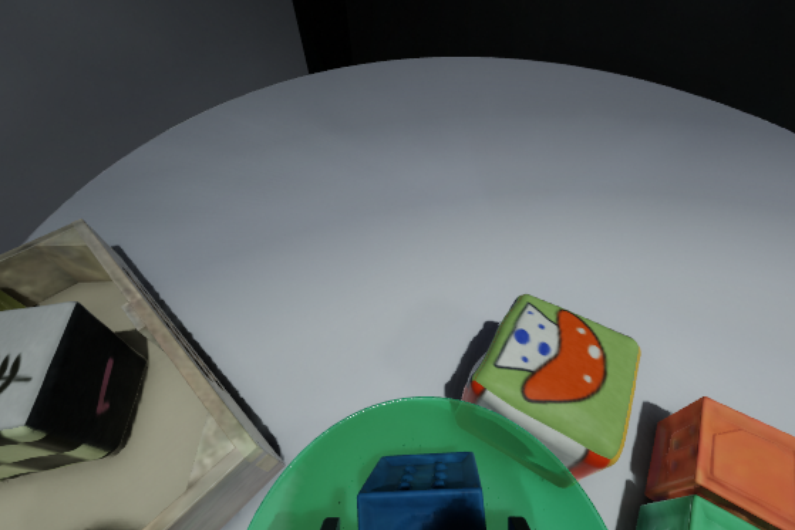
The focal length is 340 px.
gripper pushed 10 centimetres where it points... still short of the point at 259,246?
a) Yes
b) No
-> a)
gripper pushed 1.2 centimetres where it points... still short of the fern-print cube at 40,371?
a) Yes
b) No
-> a)
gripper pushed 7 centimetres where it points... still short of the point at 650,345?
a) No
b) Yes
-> b)
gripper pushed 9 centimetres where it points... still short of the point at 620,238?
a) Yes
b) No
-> a)
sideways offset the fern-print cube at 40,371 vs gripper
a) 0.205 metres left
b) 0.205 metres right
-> a)
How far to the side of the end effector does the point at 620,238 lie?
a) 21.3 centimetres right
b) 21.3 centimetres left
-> a)
